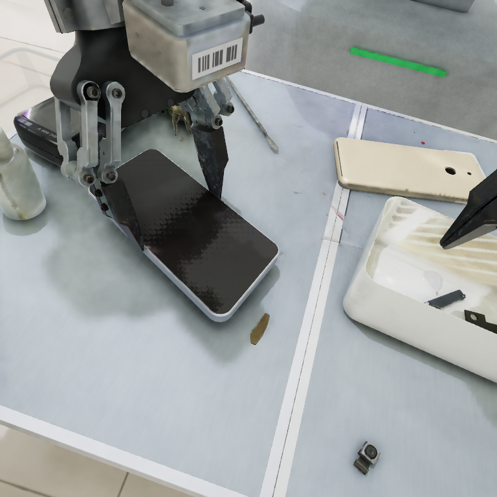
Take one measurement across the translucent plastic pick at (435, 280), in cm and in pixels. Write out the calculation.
Real size ≈ 1.7 cm
Opposite edges: (429, 270), (441, 289)
Apparent size = √((441 - 429)² + (289 - 270)²) = 22 px
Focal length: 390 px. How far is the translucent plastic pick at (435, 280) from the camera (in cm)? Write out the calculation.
Distance = focal length · real size / apparent size = 390 · 1.7 / 22 = 30.1 cm
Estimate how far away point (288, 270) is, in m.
0.295
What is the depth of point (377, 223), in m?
0.286
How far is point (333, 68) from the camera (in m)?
0.668
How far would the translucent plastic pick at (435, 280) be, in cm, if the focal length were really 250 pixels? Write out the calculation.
Distance = focal length · real size / apparent size = 250 · 1.7 / 22 = 19.3 cm
